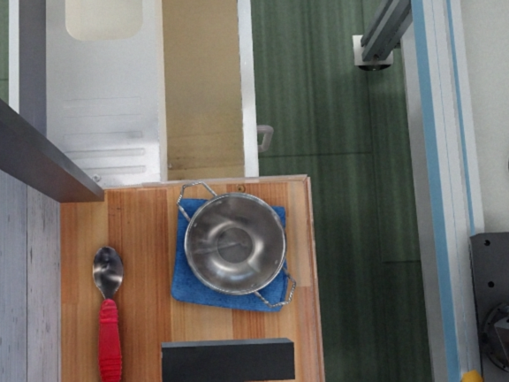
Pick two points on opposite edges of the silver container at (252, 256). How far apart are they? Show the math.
Actual span ≈ 9.7 cm
Edges: (221, 293), (250, 194)
Apparent span = √((250 - 221)² + (293 - 194)²) = 103 px
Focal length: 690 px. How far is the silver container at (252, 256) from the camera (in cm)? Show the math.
Distance from the camera = focal length × actual span / apparent span = 690 × 9.7 / 103 = 65.0 cm
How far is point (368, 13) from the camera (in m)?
1.267
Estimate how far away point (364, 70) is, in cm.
123.9
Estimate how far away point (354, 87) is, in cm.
124.7
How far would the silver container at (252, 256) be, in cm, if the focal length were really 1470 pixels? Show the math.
Distance from the camera = focal length × actual span / apparent span = 1470 × 9.7 / 103 = 138.4 cm
